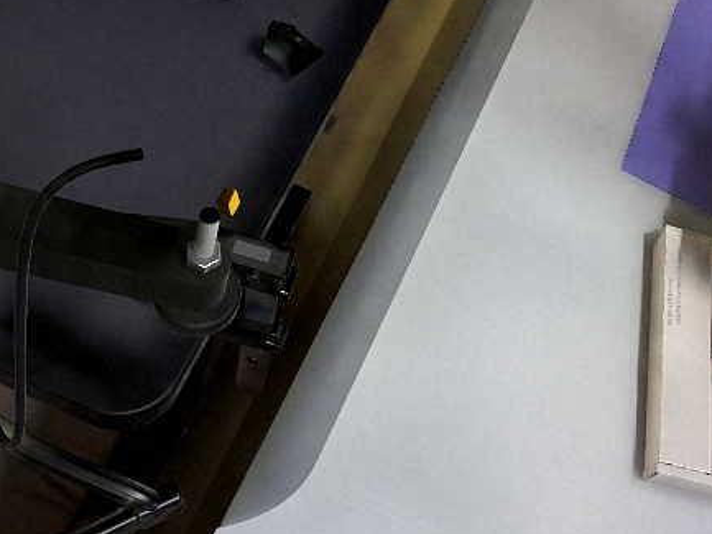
[request] How far does point [513, 281] sit from point [216, 147]?
A) 6.0 in
B) 2.9 in
C) 4.2 in
D) 8.6 in
[reply] D)
[request] How far does point [344, 214] sit from point [461, 354]?
A) 77.1 in
B) 35.1 in
[reply] B)
[request] How far does point [168, 403] sit from point [245, 73]?
A) 9.2 in
B) 16.6 in
[reply] A)
